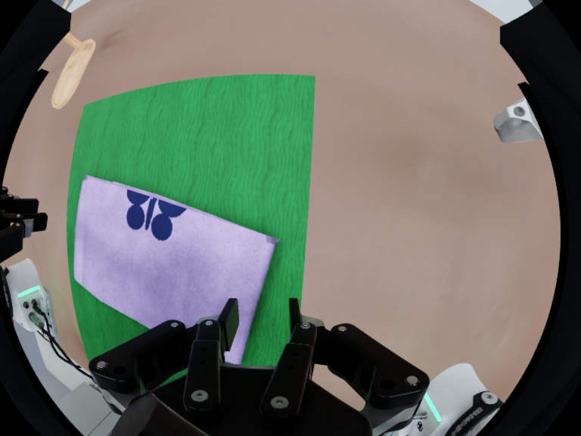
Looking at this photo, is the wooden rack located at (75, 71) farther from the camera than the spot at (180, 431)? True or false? true
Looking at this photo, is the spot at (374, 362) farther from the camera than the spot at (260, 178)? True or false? false
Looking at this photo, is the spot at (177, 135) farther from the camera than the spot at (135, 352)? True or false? true
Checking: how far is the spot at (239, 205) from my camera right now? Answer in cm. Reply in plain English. The camera is 22.4 cm from the spot at (239, 205).
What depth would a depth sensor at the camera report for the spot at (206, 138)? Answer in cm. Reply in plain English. About 22.4 cm from the camera.
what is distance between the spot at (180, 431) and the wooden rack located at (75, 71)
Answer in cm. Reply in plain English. My estimate is 75.3 cm.
